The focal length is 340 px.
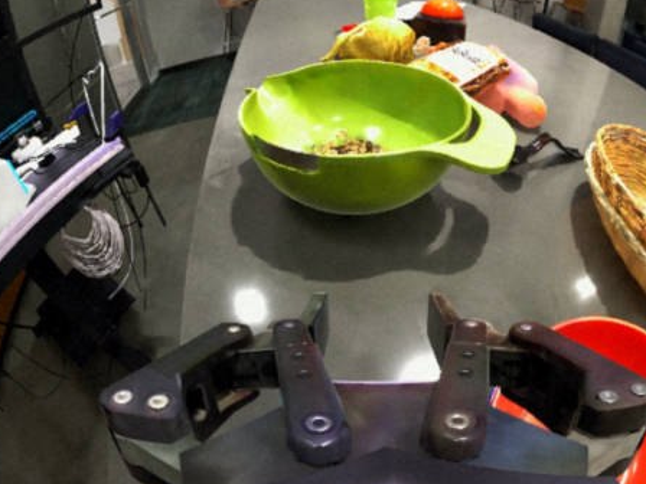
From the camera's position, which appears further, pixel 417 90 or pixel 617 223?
pixel 417 90

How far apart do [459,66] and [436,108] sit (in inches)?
4.65

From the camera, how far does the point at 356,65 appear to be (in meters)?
0.32

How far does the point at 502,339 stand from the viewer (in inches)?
4.01

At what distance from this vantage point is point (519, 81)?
0.36 metres

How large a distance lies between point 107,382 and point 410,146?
4.673 feet

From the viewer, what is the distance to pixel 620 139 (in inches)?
10.18

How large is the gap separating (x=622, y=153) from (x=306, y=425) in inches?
15.96

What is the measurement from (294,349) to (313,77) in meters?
0.31

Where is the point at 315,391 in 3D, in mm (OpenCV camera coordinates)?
(-2, 32, 68)

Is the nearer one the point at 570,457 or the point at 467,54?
the point at 570,457

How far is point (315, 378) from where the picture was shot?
0.07 metres

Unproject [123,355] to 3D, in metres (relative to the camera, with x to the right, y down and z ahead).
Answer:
(-0.571, 0.321, 0.823)

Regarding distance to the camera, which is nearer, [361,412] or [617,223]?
[361,412]

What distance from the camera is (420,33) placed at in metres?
0.56

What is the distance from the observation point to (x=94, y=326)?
0.72 m

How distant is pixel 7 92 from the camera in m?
0.68
